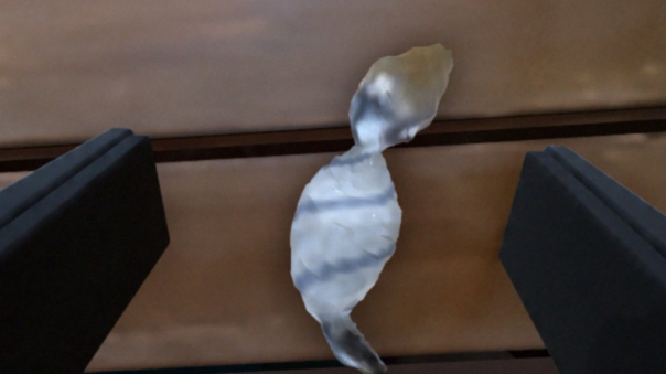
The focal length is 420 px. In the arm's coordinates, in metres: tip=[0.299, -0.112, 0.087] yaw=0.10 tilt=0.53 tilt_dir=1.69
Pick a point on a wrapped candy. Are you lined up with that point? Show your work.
Wrapped candy: at (353, 194)
Where the gripper would land: (336, 202)
Gap right in the picture ≈ 0.003 m
Gap up in the picture ≈ 0.002 m
Picture right, in the arm's axes = (cos(yaw), sin(yaw)) = (cos(0.10), sin(0.10)) = (0.995, 0.100)
Picture up, in the arm's axes = (-sin(yaw), cos(yaw)) = (-0.100, 0.995)
Move = gap right × picture right + gap up × picture up = 0.003 × (0.995, 0.100) + 0.002 × (-0.100, 0.995) = (0.003, 0.002) m
Target = tip + move = (0.299, -0.112) + (0.003, 0.002) = (0.302, -0.110) m
Distance to move = √(0.003² + 0.002²) = 0.004 m
Lined up (within 0.02 m)? 0.004 < 0.02, so yes
